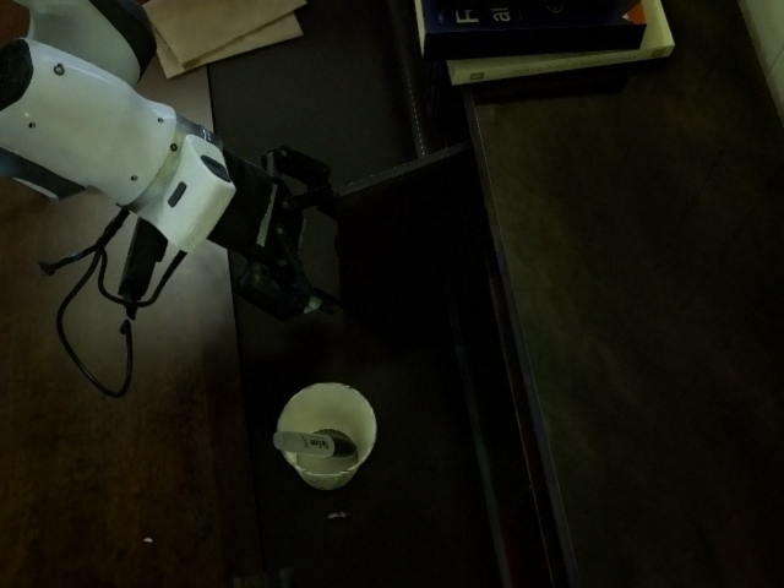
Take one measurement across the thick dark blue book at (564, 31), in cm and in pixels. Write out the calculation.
Real size ≈ 19.7 cm
Endpoints: (418, 31), (645, 31)
Apparent size = 645 − 418 = 227 px
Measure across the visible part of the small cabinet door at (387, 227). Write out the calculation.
Real size ≈ 13.9 cm
Endpoints: (334, 247), (470, 197)
Apparent size = √((470 − 334)² + (247 − 197)²) = 145 px
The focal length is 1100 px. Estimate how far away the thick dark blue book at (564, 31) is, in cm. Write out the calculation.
Distance from the camera = focal length × real size ÷ apparent size = 1100 × 19.7 ÷ 227 = 95.5 cm
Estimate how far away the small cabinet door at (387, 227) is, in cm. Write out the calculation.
Distance from the camera = focal length × real size ÷ apparent size = 1100 × 13.9 ÷ 145 = 105.4 cm
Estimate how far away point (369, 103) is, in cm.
125.5
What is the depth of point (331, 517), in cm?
105.8
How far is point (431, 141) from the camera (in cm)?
123.1
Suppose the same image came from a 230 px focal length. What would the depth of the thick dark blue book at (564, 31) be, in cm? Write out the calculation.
Distance from the camera = focal length × real size ÷ apparent size = 230 × 19.7 ÷ 227 = 20.0 cm
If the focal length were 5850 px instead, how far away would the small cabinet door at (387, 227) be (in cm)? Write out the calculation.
Distance from the camera = focal length × real size ÷ apparent size = 5850 × 13.9 ÷ 145 = 560.8 cm
